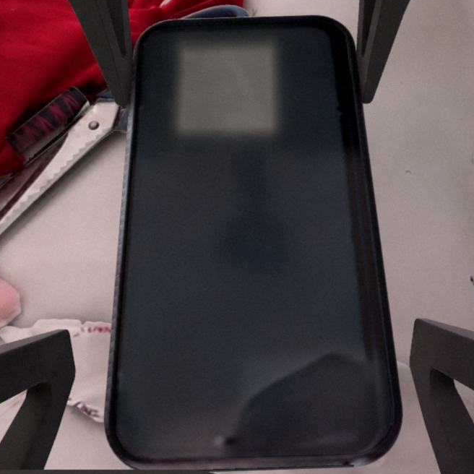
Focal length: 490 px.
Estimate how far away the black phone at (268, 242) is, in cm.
15.3
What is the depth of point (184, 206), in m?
0.16
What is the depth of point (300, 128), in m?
0.17
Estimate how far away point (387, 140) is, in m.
0.31
